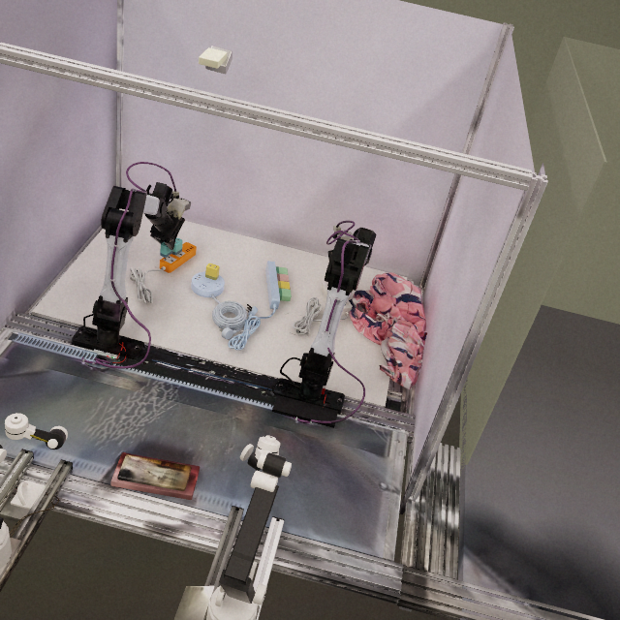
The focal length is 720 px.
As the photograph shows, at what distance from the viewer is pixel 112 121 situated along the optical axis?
8.303 ft

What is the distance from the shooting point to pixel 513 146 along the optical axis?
162.4 centimetres

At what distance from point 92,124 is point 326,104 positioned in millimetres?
776

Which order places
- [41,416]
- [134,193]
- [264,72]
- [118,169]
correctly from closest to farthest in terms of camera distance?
[41,416], [134,193], [264,72], [118,169]

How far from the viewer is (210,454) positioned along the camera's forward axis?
6.134 ft

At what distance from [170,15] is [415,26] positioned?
78.5 centimetres

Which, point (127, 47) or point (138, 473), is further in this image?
point (127, 47)

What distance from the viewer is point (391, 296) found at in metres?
2.45

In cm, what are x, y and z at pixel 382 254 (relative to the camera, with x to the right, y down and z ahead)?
(27.0, -20.9, 270.5)

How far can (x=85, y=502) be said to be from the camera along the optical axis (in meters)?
1.70

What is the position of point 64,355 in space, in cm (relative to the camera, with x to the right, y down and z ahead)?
(-70.3, 12.9, 206.7)

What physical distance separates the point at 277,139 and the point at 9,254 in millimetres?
976

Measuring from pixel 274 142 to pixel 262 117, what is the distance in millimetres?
1200

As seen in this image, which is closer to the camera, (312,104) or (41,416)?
(41,416)

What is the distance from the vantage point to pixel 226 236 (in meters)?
2.69

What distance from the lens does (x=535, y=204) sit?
133.6cm

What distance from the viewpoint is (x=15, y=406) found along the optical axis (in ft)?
6.19
